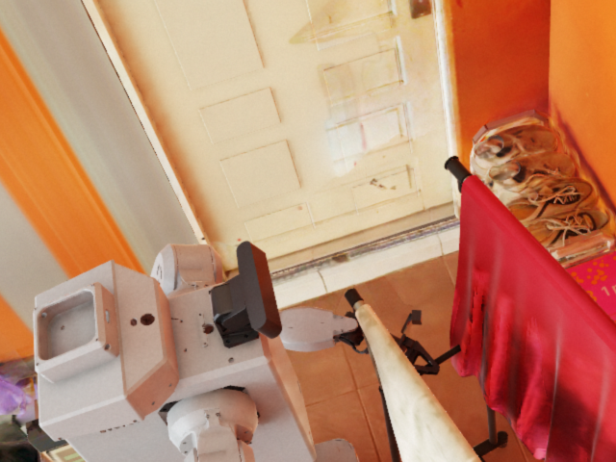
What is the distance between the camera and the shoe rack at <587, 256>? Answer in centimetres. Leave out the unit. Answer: 249
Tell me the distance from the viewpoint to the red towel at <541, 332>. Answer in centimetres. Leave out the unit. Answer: 169
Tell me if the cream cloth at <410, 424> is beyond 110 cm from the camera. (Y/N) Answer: Y.
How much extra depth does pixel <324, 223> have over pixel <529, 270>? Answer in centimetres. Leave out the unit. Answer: 146
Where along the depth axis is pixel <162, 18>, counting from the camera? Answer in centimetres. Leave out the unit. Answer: 229
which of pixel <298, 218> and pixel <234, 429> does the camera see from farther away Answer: pixel <298, 218>
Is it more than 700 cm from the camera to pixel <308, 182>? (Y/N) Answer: N.
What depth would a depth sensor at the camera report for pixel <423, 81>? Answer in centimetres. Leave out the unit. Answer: 266
